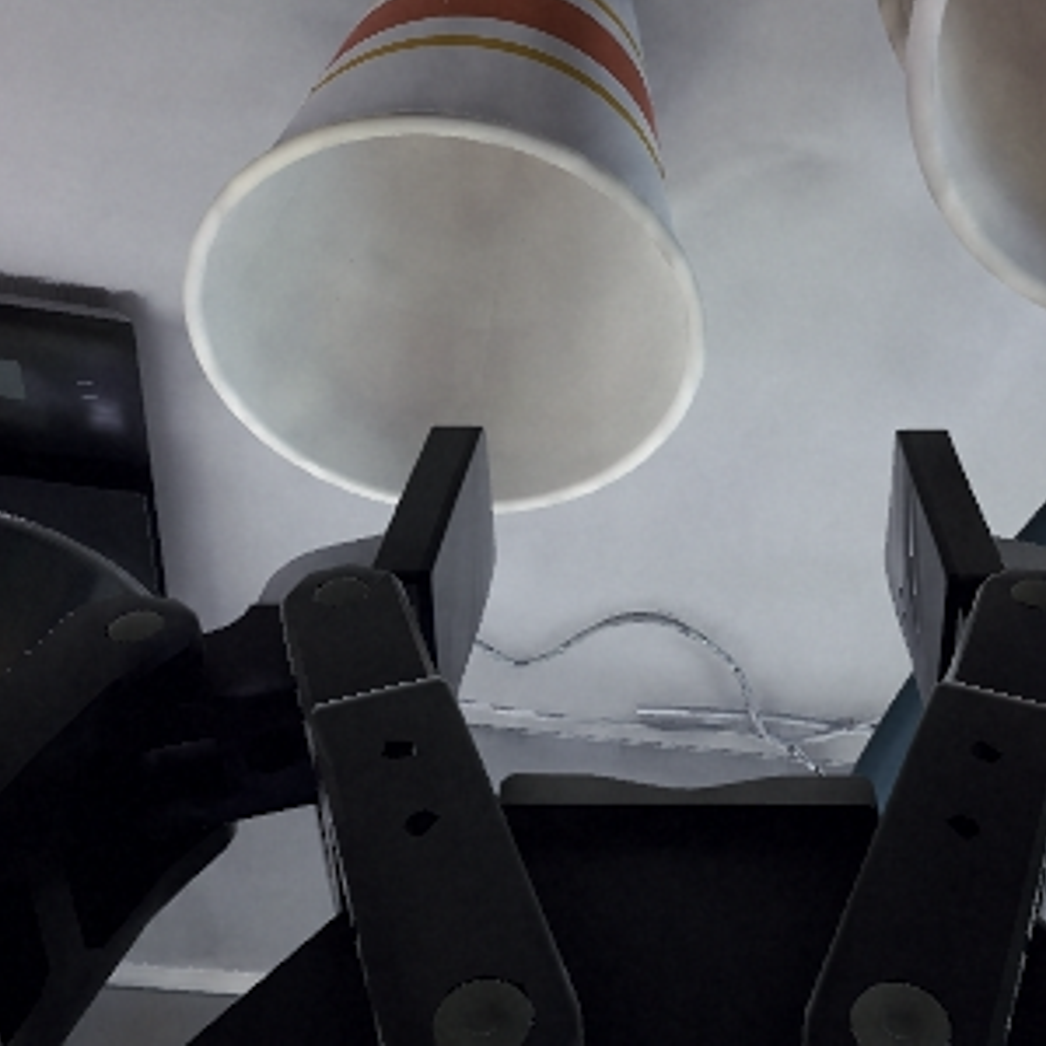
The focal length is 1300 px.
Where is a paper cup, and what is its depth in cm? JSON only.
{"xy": [439, 211], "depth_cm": 30.1}
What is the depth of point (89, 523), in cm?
38.3
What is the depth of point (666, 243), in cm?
20.9
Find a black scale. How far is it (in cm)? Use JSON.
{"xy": [68, 463], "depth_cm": 38.5}
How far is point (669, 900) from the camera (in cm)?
9.6
